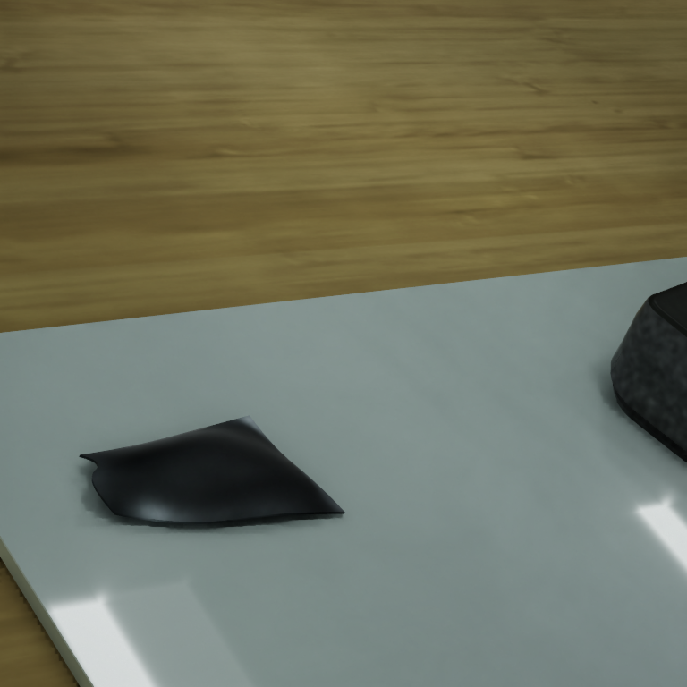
Distance of point 335,512 from the lens in cm? Answer in a sentence.
The depth is 47.8cm.
So which is further, point 54,361 or point 160,37? Answer in a sentence.
It's point 160,37.
How far does point 55,301 lie from the point of view of this shot in cm? Tell me briefly.
51.8cm, roughly.
Next, the distance between point 54,361 and point 0,258. I need it in cm. Tell me briefly.
Around 4.5cm.
Let me know the depth of point 0,258. I need it in cm. Answer in a sentence.
Point 0,258 sits about 52.5cm away.
